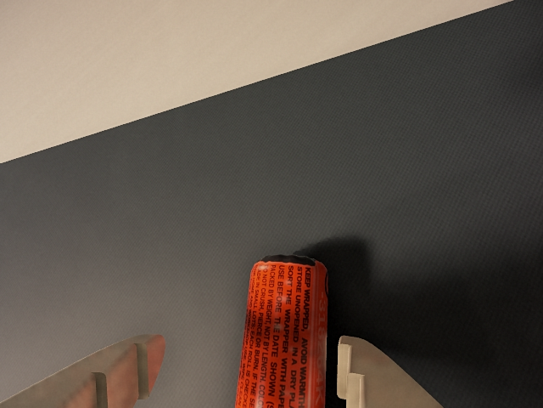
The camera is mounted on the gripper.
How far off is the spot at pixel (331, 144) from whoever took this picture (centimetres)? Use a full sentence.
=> Measured from the camera, the spot at pixel (331, 144) is 9.4 centimetres away.
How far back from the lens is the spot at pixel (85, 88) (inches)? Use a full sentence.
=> The spot at pixel (85, 88) lies at roughly 5.8 inches from the camera.
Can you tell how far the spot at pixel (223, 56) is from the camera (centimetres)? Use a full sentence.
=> The distance from the camera to the spot at pixel (223, 56) is 12.7 centimetres.
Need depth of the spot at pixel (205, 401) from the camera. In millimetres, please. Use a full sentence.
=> From the viewpoint of this photo, the spot at pixel (205, 401) is 77 millimetres away.
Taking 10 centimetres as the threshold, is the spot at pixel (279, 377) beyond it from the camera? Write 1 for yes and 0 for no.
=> 0
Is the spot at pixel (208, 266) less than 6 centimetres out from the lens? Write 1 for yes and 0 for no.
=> 0
